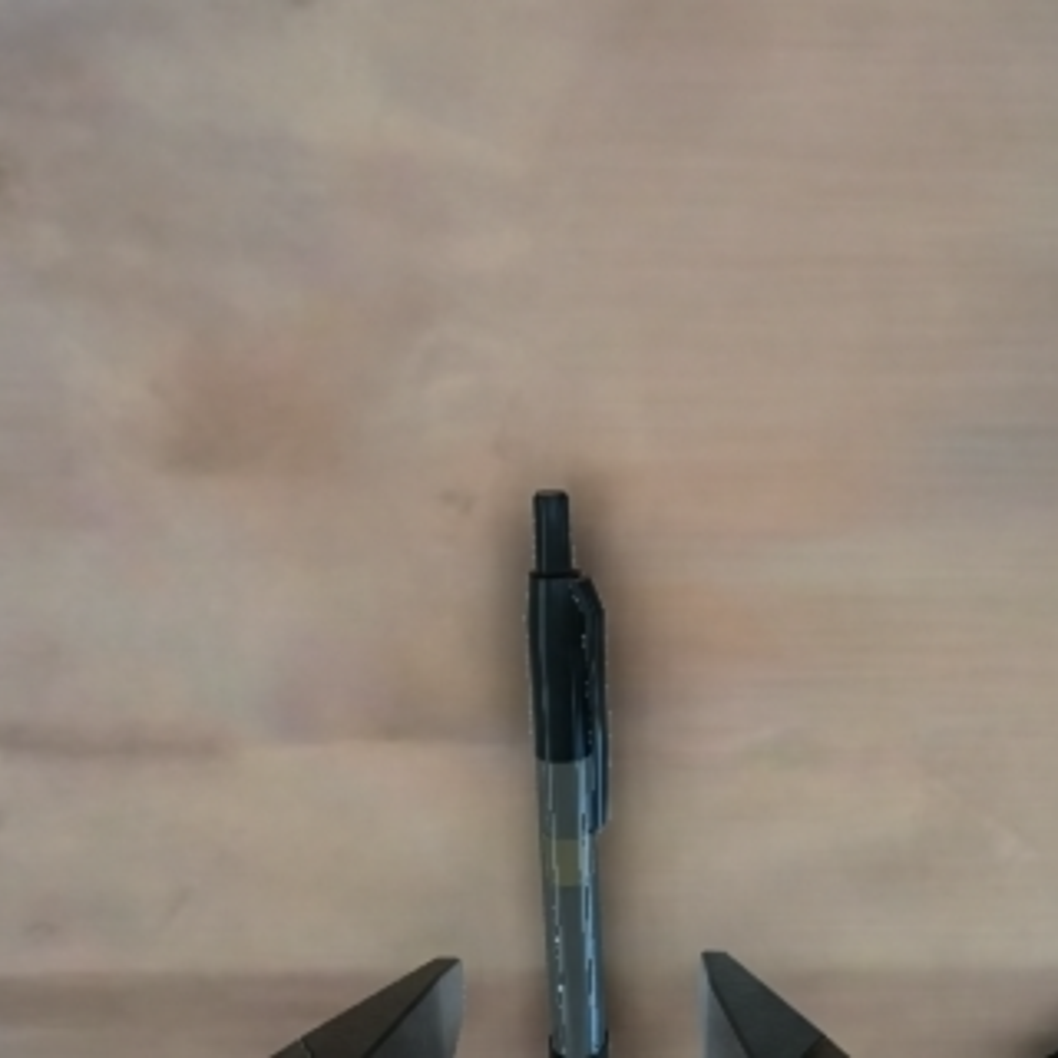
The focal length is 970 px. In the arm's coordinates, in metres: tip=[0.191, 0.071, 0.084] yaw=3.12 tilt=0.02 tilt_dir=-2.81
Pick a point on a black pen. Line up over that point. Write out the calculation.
Black pen: at (560, 752)
Where the gripper would land: (587, 926)
Offset right in the picture ≈ -0.004 m
Offset up in the picture ≈ 0.033 m
Picture right, in the arm's axes = (cos(yaw), sin(yaw)) = (cos(3.12), sin(3.12)) = (-1.000, 0.022)
Picture up, in the arm's axes = (-sin(yaw), cos(yaw)) = (-0.022, -1.000)
Move = offset right × picture right + offset up × picture up = -0.004 × (-1.000, 0.022) + 0.033 × (-0.022, -1.000) = (0.003, -0.033) m
Target = tip + move = (0.191, 0.071) + (0.003, -0.033) = (0.194, 0.038) m
Length of the move = √(0.003² + (-0.033)²) = 0.033 m
Lined up before moving (within 0.02 m)? 0.033 ≥ 0.02, so no
